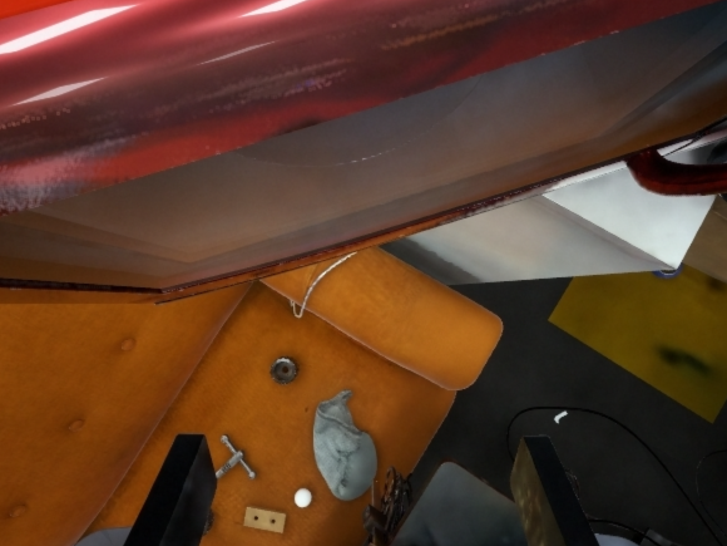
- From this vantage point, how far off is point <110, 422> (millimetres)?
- 811 mm
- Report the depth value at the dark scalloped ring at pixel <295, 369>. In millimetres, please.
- 936 mm
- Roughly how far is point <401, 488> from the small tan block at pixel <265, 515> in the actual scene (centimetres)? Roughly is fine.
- 38 cm
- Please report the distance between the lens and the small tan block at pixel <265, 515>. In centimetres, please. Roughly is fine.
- 94 cm
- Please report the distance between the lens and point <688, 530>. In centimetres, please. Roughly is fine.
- 136 cm
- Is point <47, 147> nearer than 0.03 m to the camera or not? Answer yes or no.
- no
